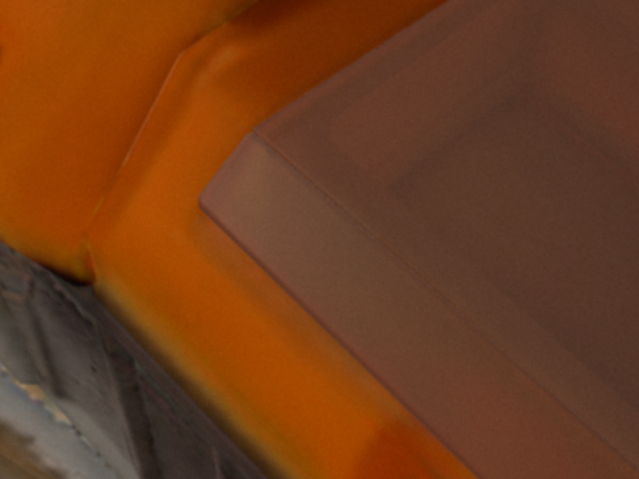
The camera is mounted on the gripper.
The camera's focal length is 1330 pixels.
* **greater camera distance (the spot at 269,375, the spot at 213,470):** the spot at 213,470
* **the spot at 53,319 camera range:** 289mm
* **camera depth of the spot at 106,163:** 192mm
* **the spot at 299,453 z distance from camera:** 175mm
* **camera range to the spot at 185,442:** 260mm
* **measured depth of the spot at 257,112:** 177mm
